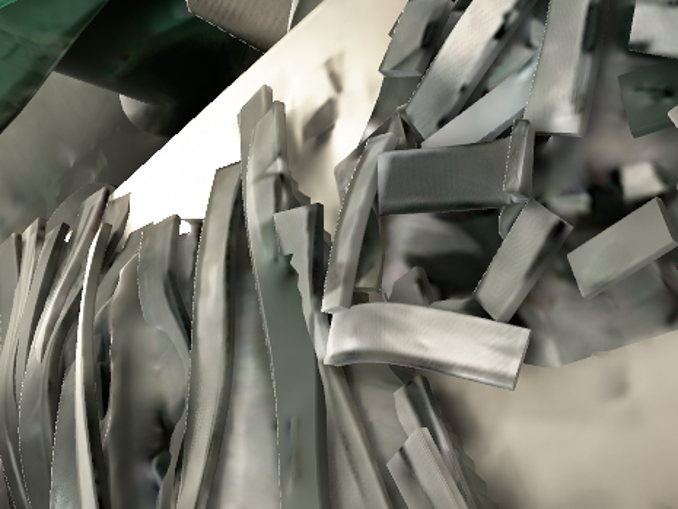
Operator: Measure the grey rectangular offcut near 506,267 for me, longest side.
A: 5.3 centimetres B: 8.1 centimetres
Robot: A
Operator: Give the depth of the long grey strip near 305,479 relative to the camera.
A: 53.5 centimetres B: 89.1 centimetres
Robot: A
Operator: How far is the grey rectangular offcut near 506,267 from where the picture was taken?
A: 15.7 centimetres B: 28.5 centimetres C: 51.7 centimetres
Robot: C
